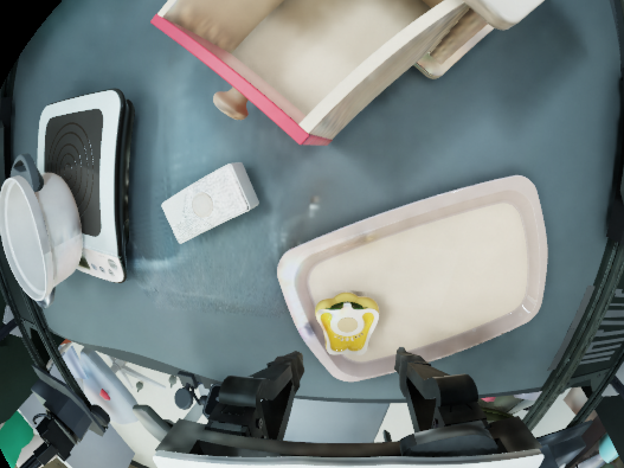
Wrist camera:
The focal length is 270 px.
### how far from the spot at (x=312, y=251) are the gripper tips right now
Answer in a sentence.
From the end effector fingertips to the spot at (x=312, y=251) it is 81mm.

### How far past the fingertips, in the pointing direction, is the white block seen at (x=224, y=200)? Answer in a sentence.
The approach-axis offset between the TCP and the white block seen at (x=224, y=200) is 6mm.

### From the fingertips, how far forward (along the gripper axis) is the spot at (x=409, y=306)? Answer in a sentence.
Only counting the approach direction, the spot at (x=409, y=306) is forward of the fingertip plane by 49mm.

### in gripper frame, up/down to the white block seen at (x=224, y=200)? Answer in a sentence.
In the wrist view, the vertical jog that puts the tool tip in line with the white block seen at (x=224, y=200) is 111mm up.

### Relative to where the hand is now, is the white block seen at (x=224, y=200) left or right? Answer in a sentence.
The side of the gripper that the white block seen at (x=224, y=200) is on is the left.

### What translation, sideways and vertical only, points the jaws at the spot at (x=409, y=306)? Answer in a sentence.
To aim the arm at the spot at (x=409, y=306), jog it 51mm right and 22mm up.

### What translation of the gripper, in its own frame, lands the fingertips on the spot at (x=535, y=420)? Answer in a sentence.
For the jaws to reach the spot at (x=535, y=420), they need to travel 281mm right, 183mm down and 87mm forward.

